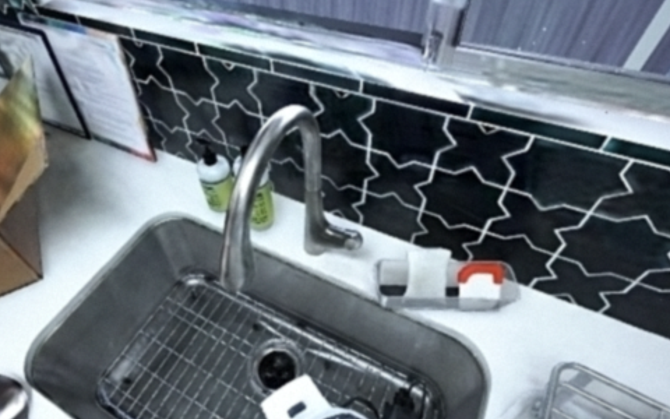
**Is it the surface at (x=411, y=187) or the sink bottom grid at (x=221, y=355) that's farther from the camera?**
The sink bottom grid at (x=221, y=355).

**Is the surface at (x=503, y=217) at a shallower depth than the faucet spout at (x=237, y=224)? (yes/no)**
No.

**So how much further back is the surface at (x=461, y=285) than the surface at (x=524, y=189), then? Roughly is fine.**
~4 inches.

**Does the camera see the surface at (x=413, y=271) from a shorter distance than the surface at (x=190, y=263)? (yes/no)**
Yes.

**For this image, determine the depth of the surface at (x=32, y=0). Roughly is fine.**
~30 inches.

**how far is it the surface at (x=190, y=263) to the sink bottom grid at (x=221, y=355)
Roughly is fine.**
~10 inches.

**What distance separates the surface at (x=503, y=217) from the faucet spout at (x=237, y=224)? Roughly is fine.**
~17 inches.

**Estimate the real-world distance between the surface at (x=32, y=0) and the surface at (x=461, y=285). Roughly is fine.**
~40 inches.

